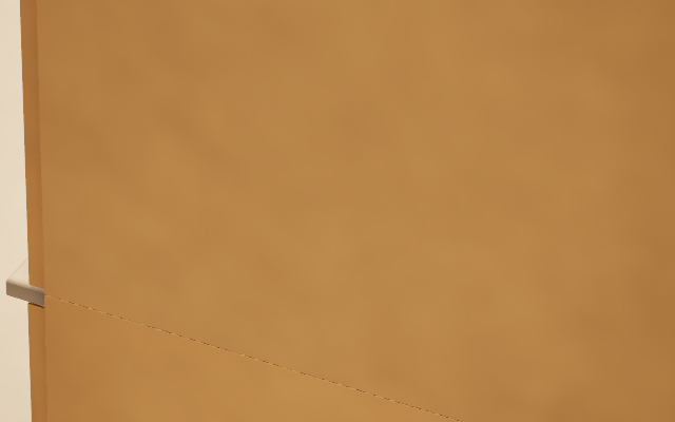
Looking through the camera, the surface at (229,206) is about 80.0 centimetres away.
The surface at (651,349) is at a depth of 76.0 centimetres.
The distance between the camera and the surface at (150,24) comes out to 76.8 centimetres.
The segment joining the surface at (534,227) and the surface at (81,16) has a length of 18.8 centimetres.
The direct distance between the surface at (229,206) and the surface at (651,349) works out to 17.1 centimetres.
